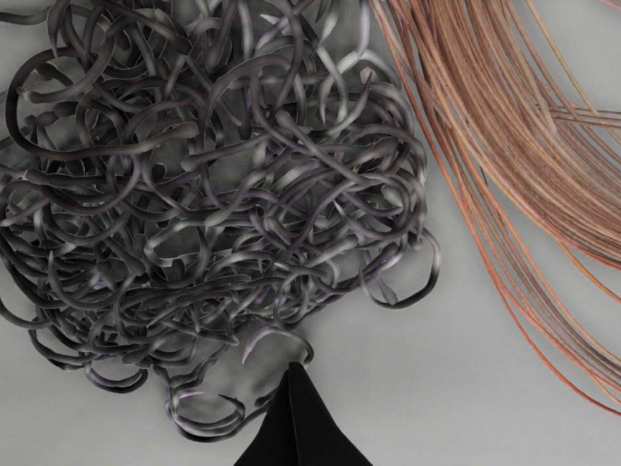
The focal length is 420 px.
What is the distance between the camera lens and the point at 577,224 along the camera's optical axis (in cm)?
9.4

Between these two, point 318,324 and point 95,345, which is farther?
point 318,324

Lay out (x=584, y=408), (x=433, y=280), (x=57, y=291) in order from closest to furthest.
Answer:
(x=57, y=291) < (x=433, y=280) < (x=584, y=408)

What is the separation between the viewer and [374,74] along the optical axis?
7.8cm

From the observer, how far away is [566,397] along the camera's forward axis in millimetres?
123

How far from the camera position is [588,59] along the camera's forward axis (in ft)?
0.281

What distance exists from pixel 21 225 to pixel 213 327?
0.050m

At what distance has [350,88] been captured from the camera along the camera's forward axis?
85 mm

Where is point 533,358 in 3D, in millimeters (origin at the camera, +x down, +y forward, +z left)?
(33, 116, -59)

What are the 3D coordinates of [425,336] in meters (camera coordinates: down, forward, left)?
(0.027, 0.112, -0.030)

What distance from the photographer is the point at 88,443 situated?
0.403ft

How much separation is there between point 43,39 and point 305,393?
88 mm

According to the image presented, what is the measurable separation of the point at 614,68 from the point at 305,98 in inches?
2.41

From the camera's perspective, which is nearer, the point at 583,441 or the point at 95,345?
the point at 95,345

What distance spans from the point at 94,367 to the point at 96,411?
0.66 inches

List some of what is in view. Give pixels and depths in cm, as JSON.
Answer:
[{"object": "thin curved strand", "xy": [308, 347], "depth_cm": 10.7}]

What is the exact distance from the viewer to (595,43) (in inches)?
3.32

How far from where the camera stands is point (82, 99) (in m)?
0.070
